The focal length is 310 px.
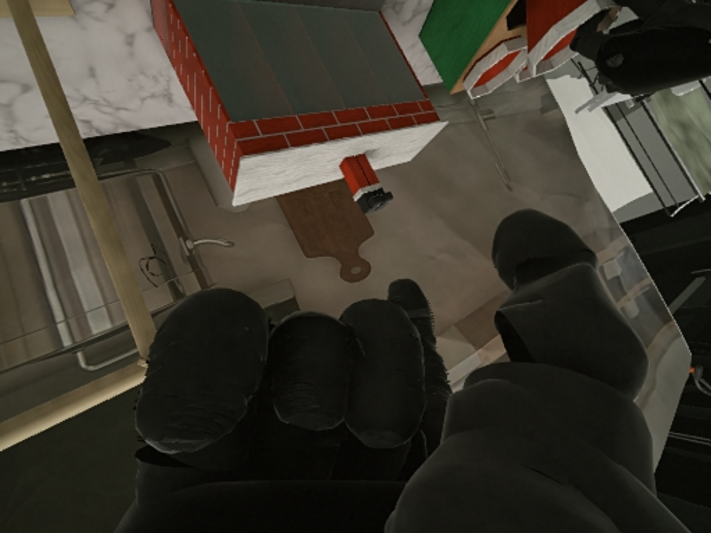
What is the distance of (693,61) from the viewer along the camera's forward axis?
1.011 ft

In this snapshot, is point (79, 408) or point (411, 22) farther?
point (411, 22)

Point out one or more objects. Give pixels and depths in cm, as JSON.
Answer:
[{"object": "white lid", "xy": [317, 168], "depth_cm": 35.0}, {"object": "wooden rack", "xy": [72, 135], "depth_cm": 24.0}, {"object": "hat", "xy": [477, 77], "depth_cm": 50.9}]

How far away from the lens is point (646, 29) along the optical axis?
321 millimetres

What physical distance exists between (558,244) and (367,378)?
0.193ft

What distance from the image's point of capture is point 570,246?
78 mm

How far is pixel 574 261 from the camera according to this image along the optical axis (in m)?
0.074

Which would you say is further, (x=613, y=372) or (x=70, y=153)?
(x=70, y=153)

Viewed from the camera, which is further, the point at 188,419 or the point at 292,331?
the point at 292,331

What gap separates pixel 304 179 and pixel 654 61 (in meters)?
0.390

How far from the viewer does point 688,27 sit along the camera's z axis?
0.999 feet

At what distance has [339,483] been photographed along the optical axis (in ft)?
0.197

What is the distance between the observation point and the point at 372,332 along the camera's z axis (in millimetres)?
69

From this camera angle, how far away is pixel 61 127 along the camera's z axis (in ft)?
0.782

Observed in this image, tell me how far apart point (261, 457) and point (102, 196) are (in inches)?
10.16

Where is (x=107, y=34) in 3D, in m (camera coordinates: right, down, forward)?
(-0.272, -0.255, 0.342)

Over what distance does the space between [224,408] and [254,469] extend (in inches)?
1.51

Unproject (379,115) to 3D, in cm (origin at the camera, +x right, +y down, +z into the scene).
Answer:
(2.8, -17.5, 36.2)
